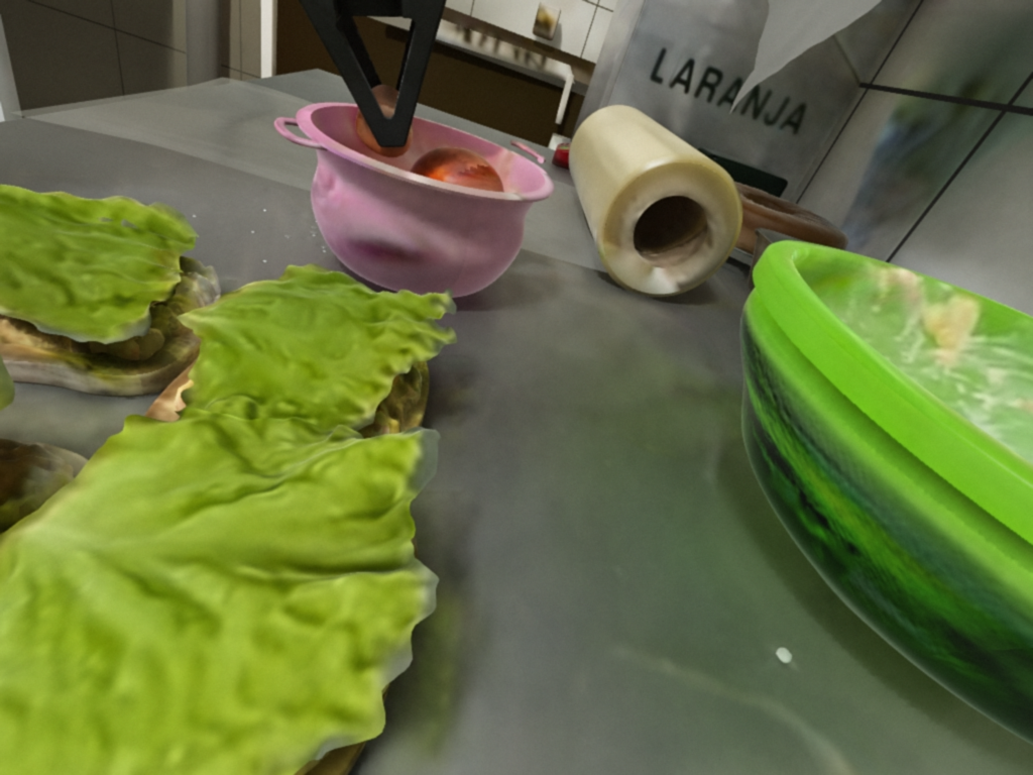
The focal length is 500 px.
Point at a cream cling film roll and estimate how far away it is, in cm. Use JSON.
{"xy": [669, 232], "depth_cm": 48.5}
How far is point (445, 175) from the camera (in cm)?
30.1
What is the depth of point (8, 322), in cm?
18.0
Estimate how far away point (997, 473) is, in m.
0.112
